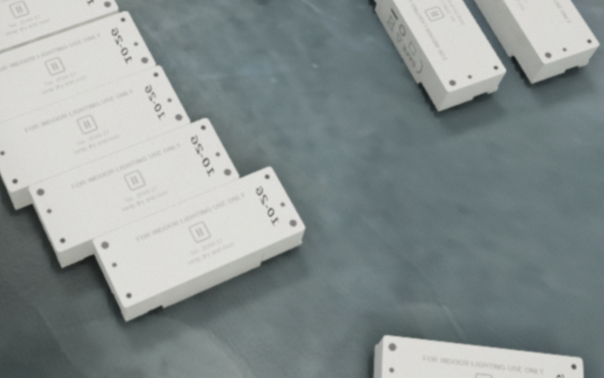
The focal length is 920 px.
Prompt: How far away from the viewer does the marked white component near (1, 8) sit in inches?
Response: The depth is 18.7 inches.

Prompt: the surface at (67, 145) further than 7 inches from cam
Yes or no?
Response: Yes.

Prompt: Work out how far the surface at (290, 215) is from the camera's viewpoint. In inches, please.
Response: The depth is 17.5 inches.

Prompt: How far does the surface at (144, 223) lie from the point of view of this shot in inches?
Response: It's about 17.0 inches away.

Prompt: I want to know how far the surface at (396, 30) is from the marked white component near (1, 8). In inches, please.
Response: Somewhere around 8.4 inches.

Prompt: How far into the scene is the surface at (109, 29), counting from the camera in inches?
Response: It's about 18.8 inches away.

